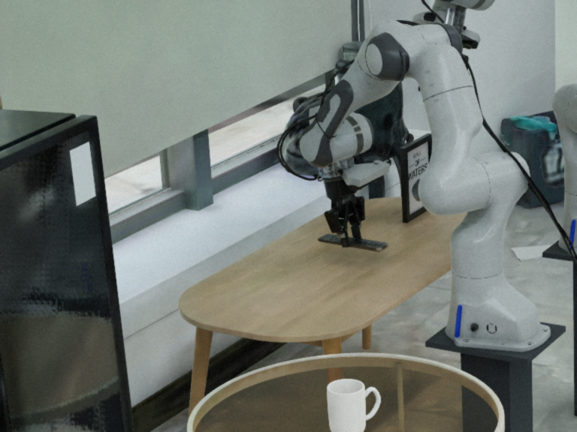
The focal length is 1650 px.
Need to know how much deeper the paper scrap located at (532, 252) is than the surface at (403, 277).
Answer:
Approximately 1.40m
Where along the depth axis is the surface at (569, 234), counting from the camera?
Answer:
Approximately 3.98m
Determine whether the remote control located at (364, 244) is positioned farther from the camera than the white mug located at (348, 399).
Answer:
Yes
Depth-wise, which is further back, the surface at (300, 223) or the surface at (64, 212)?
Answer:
The surface at (300, 223)
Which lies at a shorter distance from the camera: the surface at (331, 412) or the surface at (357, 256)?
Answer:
The surface at (331, 412)
